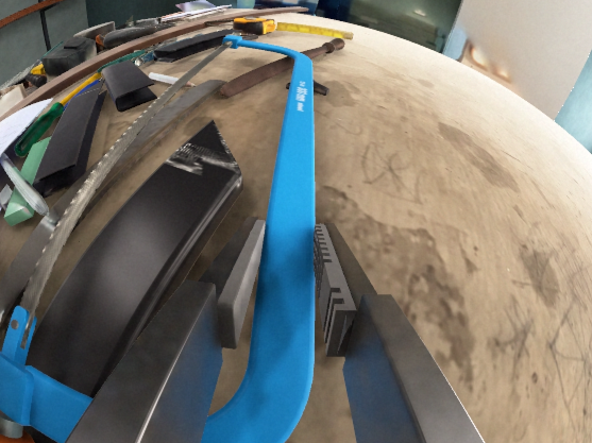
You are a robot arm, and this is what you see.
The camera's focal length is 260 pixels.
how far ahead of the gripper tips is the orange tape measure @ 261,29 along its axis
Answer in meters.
0.359 meters

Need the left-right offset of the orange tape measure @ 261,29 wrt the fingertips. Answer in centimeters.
left: 5.7 centimeters

